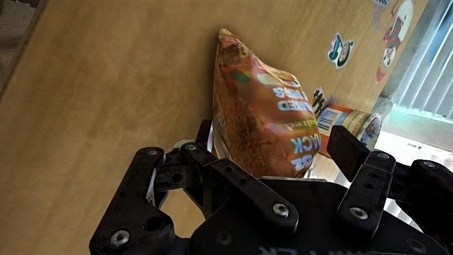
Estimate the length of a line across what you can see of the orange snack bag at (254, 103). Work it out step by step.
True size ≈ 7.0 cm
Endpoints: (213, 104), (309, 103)
Apparent size = √((309 − 213)² + (104 − 103)²) = 96 px
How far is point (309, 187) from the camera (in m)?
0.09
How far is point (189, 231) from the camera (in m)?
0.22
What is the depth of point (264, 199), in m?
0.08
